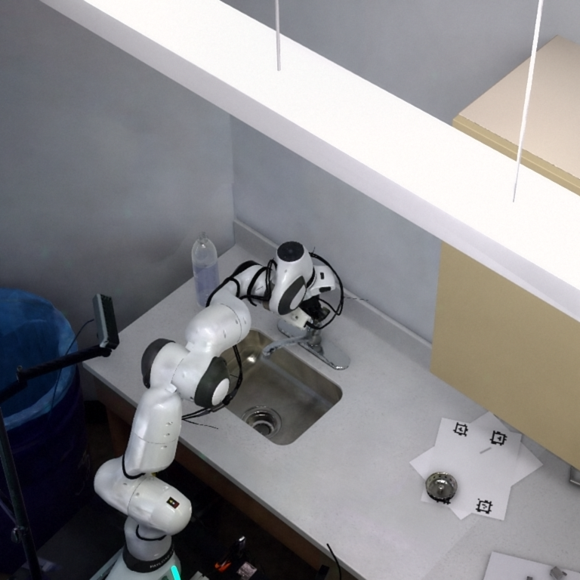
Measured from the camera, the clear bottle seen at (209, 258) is 3.76 m away.
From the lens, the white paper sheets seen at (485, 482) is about 3.50 m away.
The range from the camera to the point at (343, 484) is 3.51 m.
